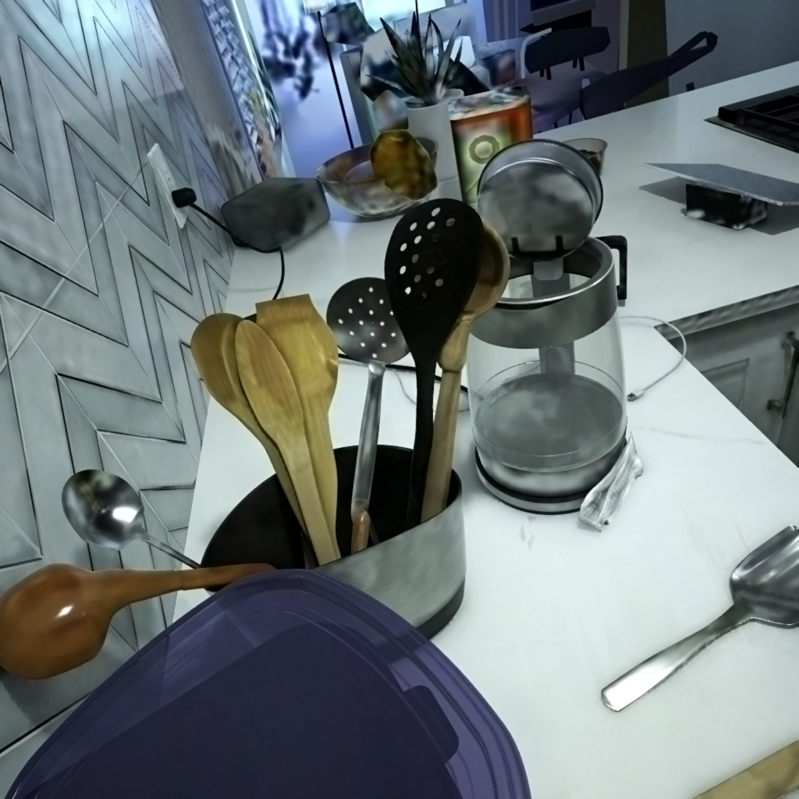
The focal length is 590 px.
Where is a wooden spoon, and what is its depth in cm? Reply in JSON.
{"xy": [275, 407], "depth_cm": 47.2}
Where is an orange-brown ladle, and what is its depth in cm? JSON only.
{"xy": [58, 634], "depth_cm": 35.0}
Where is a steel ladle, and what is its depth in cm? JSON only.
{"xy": [97, 508], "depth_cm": 43.8}
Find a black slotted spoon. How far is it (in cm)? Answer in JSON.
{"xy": [425, 345], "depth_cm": 43.6}
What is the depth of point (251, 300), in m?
1.133
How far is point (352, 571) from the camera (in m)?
0.416
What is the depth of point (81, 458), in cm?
50.9
